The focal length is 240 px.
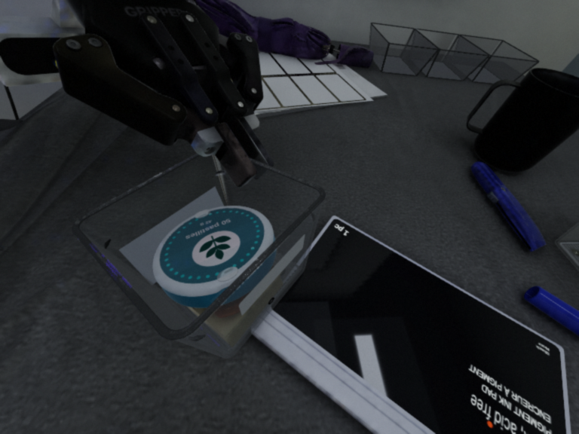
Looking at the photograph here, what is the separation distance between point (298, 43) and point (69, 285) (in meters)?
0.502

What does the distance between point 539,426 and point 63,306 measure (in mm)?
313

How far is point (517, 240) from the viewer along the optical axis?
257mm

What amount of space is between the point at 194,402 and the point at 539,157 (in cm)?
44.1

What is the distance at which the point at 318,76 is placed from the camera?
1.446 ft

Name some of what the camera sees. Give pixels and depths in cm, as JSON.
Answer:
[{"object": "clear plastic tray", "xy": [479, 56], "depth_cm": 47.7}, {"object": "white sheets", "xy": [291, 84], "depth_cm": 40.6}, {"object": "black mug", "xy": [537, 105], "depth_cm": 26.7}]

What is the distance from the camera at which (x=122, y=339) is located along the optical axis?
0.527ft

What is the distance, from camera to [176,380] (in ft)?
0.495

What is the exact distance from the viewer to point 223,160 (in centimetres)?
16.1

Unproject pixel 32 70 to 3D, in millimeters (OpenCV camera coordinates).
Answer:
(-192, -110, 180)

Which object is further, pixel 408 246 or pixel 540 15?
pixel 540 15

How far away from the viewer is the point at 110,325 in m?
0.165

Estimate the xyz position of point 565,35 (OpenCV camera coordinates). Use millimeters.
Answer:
(702, -462, 614)

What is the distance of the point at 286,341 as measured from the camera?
0.512 feet

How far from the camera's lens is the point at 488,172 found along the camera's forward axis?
0.302 meters

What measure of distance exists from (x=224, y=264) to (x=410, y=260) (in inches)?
6.11

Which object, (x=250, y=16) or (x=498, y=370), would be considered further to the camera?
(x=250, y=16)
